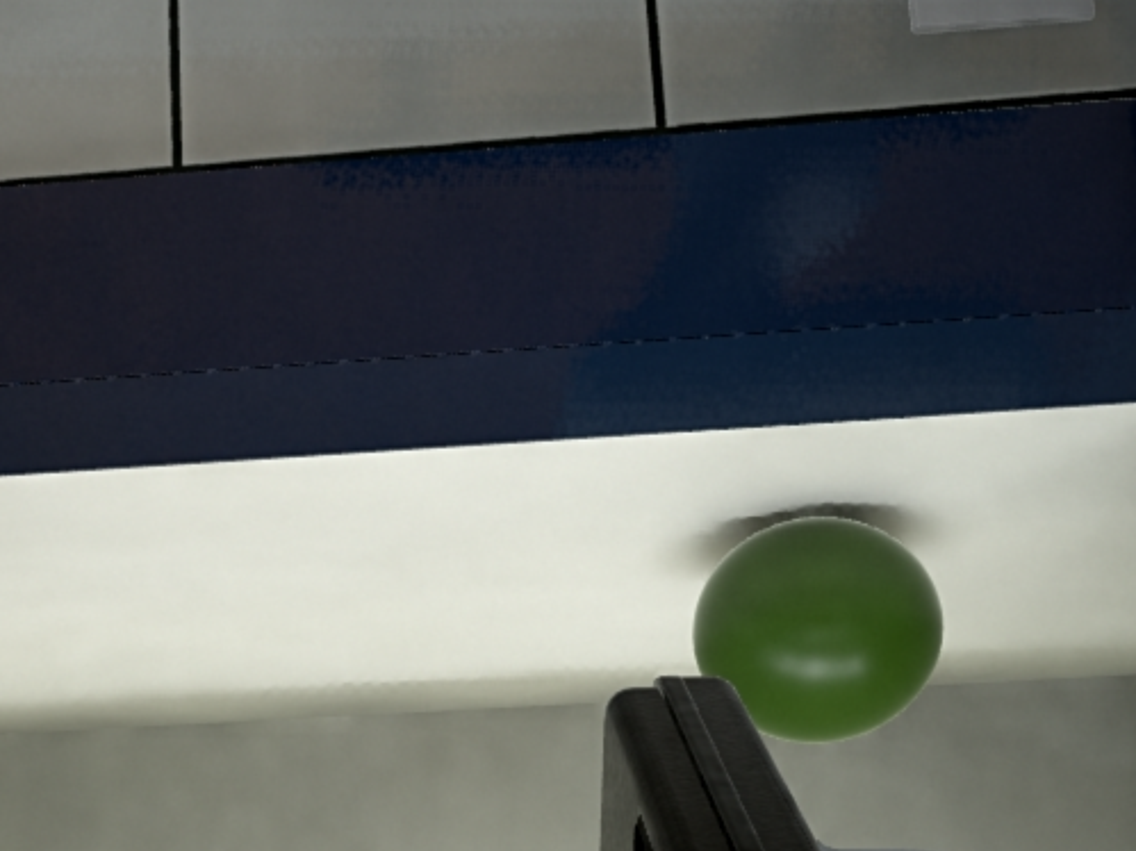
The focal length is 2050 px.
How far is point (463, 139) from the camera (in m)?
0.849
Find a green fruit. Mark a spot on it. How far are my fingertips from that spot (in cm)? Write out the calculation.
Where the fingertips would meet: at (662, 786), depth ≈ 17.1 cm
Green fruit: at (863, 633), depth ≈ 50.0 cm
Ahead = object depth − fingertip depth = 50.0 − 17.1 = 32.9 cm
Right of the fingertips ≈ 11.0 cm
Down from the fingertips ≈ -1.4 cm
Total distance = √(ahead² + right² + down²) = √(32.9² + 11.0² + (-1.4)²) = 34.7 cm
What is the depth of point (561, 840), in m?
0.759
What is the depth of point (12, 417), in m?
0.477
